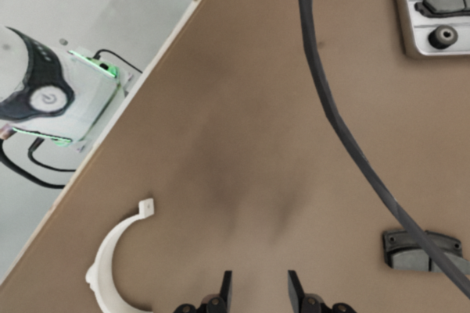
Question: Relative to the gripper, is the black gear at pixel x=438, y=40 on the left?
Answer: no

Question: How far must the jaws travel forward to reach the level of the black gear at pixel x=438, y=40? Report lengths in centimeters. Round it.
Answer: 3 centimeters

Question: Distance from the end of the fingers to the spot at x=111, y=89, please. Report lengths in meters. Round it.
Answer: 0.39 meters

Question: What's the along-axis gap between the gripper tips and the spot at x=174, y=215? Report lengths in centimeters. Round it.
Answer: 5 centimeters

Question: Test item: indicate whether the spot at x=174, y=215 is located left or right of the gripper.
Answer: left

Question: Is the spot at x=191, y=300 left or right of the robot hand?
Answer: left

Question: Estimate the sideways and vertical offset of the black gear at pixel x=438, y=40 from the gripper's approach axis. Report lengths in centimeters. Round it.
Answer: right by 24 centimeters / up by 27 centimeters

